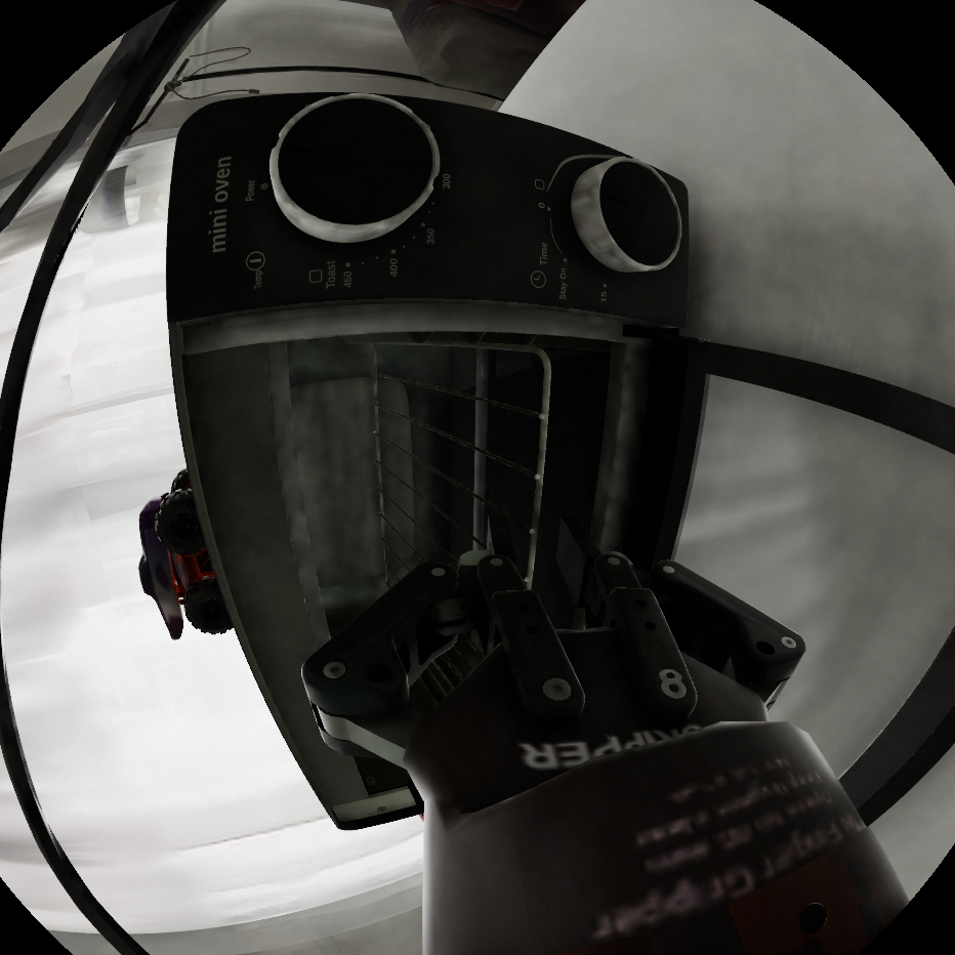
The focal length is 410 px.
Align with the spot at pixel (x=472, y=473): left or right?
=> left
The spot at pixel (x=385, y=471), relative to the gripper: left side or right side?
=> left
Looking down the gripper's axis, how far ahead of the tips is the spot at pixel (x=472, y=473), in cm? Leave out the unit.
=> 15.8
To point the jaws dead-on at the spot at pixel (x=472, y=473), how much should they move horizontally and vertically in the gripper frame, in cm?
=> left: 1.9 / down: 2.4
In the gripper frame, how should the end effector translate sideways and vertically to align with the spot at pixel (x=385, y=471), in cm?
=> left: 9.3 / down: 2.7
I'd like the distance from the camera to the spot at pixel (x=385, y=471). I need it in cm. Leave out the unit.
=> 34.4
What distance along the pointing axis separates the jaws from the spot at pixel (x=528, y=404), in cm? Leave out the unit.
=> 9.9
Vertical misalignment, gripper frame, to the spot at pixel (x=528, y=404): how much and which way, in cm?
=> up: 4.2
